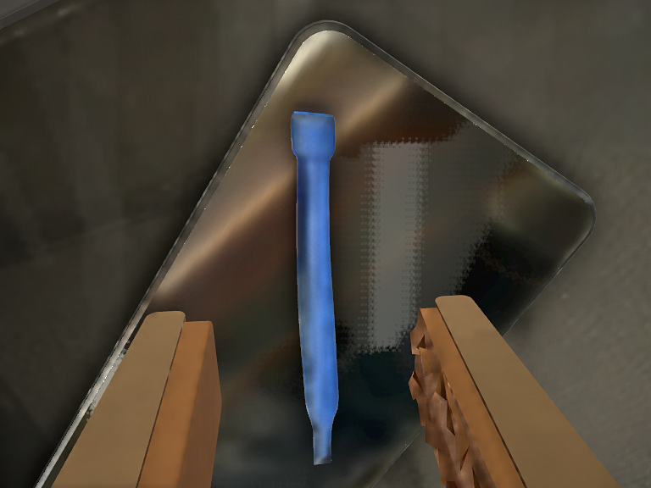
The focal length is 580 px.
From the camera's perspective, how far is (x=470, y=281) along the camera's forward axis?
0.13m

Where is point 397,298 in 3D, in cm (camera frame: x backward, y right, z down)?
(-12.8, 1.6, 1.2)

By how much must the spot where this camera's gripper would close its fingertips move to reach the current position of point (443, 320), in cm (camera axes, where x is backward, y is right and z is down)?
(0.5, 1.4, -0.5)

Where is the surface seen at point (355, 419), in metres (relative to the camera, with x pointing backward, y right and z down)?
(-0.141, 0.007, 0.043)

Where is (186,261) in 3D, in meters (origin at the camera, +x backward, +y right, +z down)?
(-0.121, -0.029, 0.004)

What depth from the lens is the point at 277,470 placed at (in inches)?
5.75

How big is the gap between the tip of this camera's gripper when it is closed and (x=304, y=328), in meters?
0.06

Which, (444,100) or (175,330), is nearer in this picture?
(175,330)

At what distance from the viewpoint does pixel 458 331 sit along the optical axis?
0.06 m

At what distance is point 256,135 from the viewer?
0.364ft

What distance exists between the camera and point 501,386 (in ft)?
0.17

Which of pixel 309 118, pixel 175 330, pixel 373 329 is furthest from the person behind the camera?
pixel 373 329

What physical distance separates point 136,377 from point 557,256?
0.326 feet

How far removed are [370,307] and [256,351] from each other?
0.090 ft

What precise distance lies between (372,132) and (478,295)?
0.04 meters

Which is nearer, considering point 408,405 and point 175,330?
point 175,330

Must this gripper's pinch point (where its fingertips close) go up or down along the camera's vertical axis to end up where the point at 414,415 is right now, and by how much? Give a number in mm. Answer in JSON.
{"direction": "down", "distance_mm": 29}

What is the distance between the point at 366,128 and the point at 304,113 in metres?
0.01

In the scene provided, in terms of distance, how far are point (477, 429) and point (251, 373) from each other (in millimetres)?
91

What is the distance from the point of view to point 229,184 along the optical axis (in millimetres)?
114

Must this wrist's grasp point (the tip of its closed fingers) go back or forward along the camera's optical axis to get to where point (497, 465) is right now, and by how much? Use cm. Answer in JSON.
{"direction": "back", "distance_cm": 2.4}

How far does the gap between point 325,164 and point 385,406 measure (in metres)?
0.06

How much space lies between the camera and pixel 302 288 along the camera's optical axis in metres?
0.12

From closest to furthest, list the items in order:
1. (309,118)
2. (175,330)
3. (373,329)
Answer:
(175,330) → (309,118) → (373,329)

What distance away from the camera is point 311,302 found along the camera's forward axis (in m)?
0.12

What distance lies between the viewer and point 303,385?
0.14 meters

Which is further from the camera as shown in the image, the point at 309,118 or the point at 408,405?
the point at 408,405
